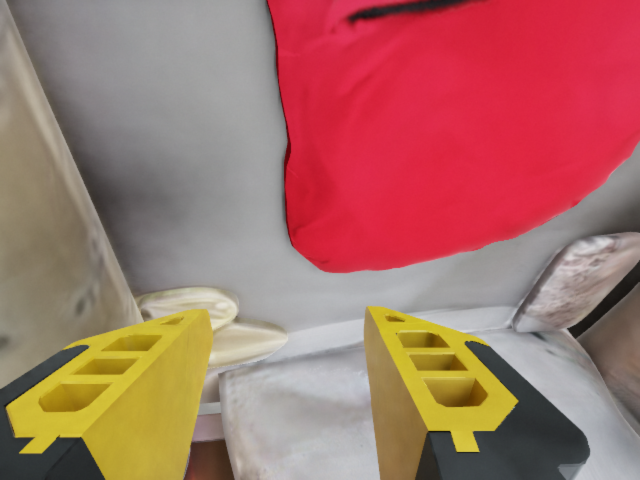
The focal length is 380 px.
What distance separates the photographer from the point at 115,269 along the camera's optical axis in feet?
0.760

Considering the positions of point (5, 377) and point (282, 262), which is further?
point (282, 262)

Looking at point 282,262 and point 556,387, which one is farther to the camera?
point 556,387

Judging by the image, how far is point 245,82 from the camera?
201mm

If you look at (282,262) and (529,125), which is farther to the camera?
(282,262)

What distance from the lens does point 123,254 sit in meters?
0.282

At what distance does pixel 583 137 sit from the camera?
0.227m

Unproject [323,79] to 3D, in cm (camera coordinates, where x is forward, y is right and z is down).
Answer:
(18.2, 0.2, -7.7)

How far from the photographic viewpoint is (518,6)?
0.168 m

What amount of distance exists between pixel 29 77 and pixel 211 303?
216 millimetres

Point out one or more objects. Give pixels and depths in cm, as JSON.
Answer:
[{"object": "mottled cloth", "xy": [586, 268], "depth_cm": 35.7}]

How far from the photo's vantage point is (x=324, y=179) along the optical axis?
0.226 meters

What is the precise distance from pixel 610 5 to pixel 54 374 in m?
0.250

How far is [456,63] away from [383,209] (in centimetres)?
9.6

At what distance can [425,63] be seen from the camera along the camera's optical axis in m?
0.181

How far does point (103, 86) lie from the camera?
0.193 meters

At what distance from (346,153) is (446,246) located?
0.400ft

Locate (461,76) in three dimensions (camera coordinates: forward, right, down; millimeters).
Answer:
(188, 70, -81)
